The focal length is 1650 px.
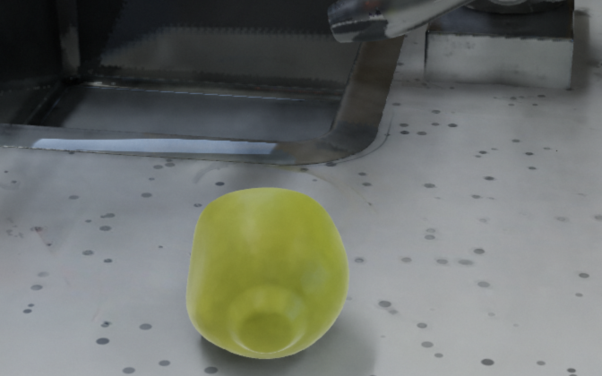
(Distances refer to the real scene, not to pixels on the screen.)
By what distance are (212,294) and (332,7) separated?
20.3 cm

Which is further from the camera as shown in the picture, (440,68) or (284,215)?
(440,68)

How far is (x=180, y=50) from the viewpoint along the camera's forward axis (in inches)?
29.50

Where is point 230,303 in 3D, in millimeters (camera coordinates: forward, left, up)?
(380, 16, -27)

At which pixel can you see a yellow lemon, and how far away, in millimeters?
[292,285], 379 millimeters

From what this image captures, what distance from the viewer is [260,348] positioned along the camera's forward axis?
0.379 m

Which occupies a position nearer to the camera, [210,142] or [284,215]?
[284,215]

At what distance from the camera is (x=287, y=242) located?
382mm

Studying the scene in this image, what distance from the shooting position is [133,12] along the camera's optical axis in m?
0.747

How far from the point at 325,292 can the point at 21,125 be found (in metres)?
0.180

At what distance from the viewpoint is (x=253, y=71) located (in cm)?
74.7

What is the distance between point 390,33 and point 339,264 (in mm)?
184

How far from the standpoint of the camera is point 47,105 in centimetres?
73.3

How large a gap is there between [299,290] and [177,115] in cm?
35.5

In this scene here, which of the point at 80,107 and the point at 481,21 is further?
the point at 80,107

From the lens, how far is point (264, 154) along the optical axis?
512mm

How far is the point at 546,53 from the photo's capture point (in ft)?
1.856

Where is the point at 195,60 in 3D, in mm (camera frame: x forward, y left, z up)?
(750, 48, 58)
